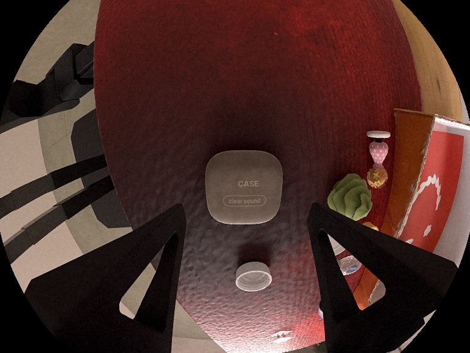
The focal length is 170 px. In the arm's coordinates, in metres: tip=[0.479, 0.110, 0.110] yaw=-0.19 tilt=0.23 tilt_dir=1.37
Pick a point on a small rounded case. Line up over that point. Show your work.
Small rounded case: pixel (238, 176)
Going straight down, the gripper lands at: (246, 200)
Gap right in the image ≈ -0.005 m
Gap up in the image ≈ 0.015 m
Image right, in the arm's axes = (cos(yaw), sin(yaw)) = (cos(-0.19), sin(-0.19)) = (0.982, -0.189)
Image up, in the arm's axes = (-sin(yaw), cos(yaw)) = (0.189, 0.982)
Move = gap right · image right + gap up · image up = -0.005 · (0.982, -0.189) + 0.015 · (0.189, 0.982) = (-0.002, 0.016) m
Goal = tip + move = (0.479, 0.110) + (-0.002, 0.016) = (0.477, 0.126) m
Length of the move = √((-0.002)² + 0.016²) = 0.016 m
Lined up to begin with (within 0.02 m)? 0.016 < 0.02, so yes
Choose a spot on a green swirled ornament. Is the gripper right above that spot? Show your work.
Green swirled ornament: pixel (344, 194)
Going straight down, the gripper lands at: (246, 200)
Gap right in the image ≈ 0.074 m
Gap up in the image ≈ 0.000 m
Image right, in the arm's axes = (cos(yaw), sin(yaw)) = (cos(-0.19), sin(-0.19)) = (0.982, -0.189)
Image up, in the arm's axes = (-sin(yaw), cos(yaw)) = (0.189, 0.982)
Move = gap right · image right + gap up · image up = 0.074 · (0.982, -0.189) + 0.000 · (0.189, 0.982) = (0.073, -0.014) m
Goal = tip + move = (0.479, 0.110) + (0.073, -0.014) = (0.552, 0.096) m
Length of the move = √(0.073² + (-0.014)²) = 0.074 m
Lined up (within 0.02 m)? 0.074 ≥ 0.02, so no
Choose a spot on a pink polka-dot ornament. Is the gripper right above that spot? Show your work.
Pink polka-dot ornament: pixel (377, 179)
Going straight down, the gripper lands at: (246, 200)
Gap right in the image ≈ 0.113 m
Gap up in the image ≈ 0.012 m
Image right, in the arm's axes = (cos(yaw), sin(yaw)) = (cos(-0.19), sin(-0.19)) = (0.982, -0.189)
Image up, in the arm's axes = (-sin(yaw), cos(yaw)) = (0.189, 0.982)
Move = gap right · image right + gap up · image up = 0.113 · (0.982, -0.189) + 0.012 · (0.189, 0.982) = (0.113, -0.010) m
Goal = tip + move = (0.479, 0.110) + (0.113, -0.010) = (0.592, 0.100) m
Length of the move = √(0.113² + (-0.010)²) = 0.113 m
Lined up (within 0.02 m)? 0.113 ≥ 0.02, so no
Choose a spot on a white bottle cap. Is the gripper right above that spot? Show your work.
White bottle cap: pixel (251, 277)
Going straight down, the gripper lands at: (246, 200)
Gap right in the image ≈ 0.011 m
Gap up in the image ≈ -0.100 m
Image right, in the arm's axes = (cos(yaw), sin(yaw)) = (cos(-0.19), sin(-0.19)) = (0.982, -0.189)
Image up, in the arm's axes = (-sin(yaw), cos(yaw)) = (0.189, 0.982)
Move = gap right · image right + gap up · image up = 0.011 · (0.982, -0.189) + (-0.100) · (0.189, 0.982) = (-0.008, -0.100) m
Goal = tip + move = (0.479, 0.110) + (-0.008, -0.100) = (0.471, 0.010) m
Length of the move = √((-0.008)² + (-0.100)²) = 0.100 m
Lined up (within 0.02 m)? 0.100 ≥ 0.02, so no
